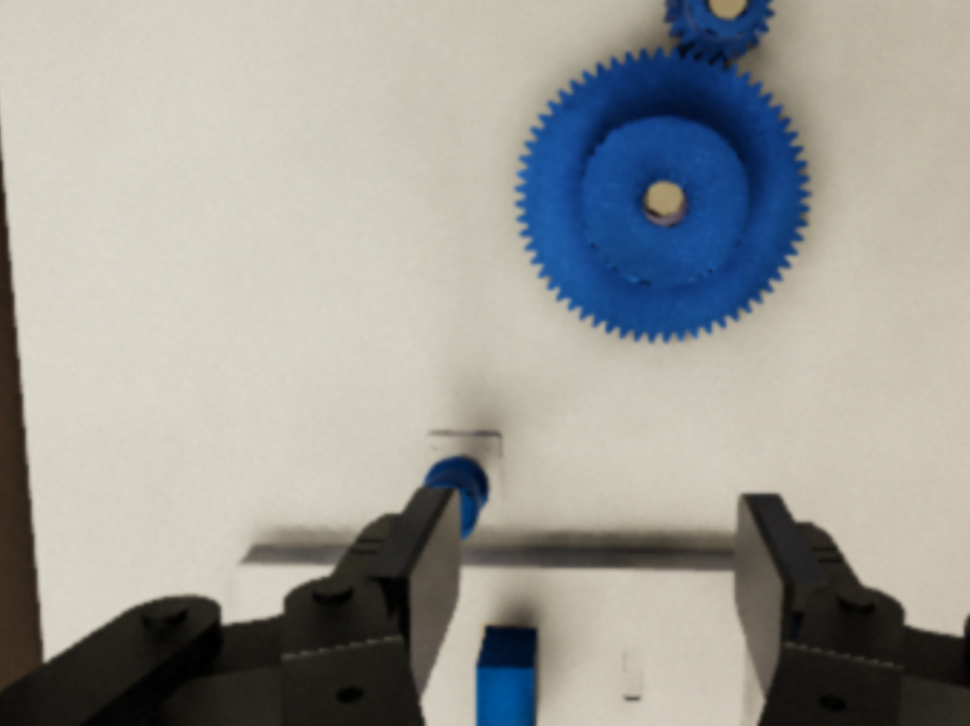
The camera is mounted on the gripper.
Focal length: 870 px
Input: Looking at the picture, what's the actual width of the blue round gear at (741, 147)?
Output: 2.4 in
Input: Compute the depth of the blue round gear at (741, 147) in camera coordinates.
Output: 7.1 in
Input: What is the distance between the blue small gear at (690, 27) and the blue round gear at (741, 147), measured point to point?
Output: 1.0 in
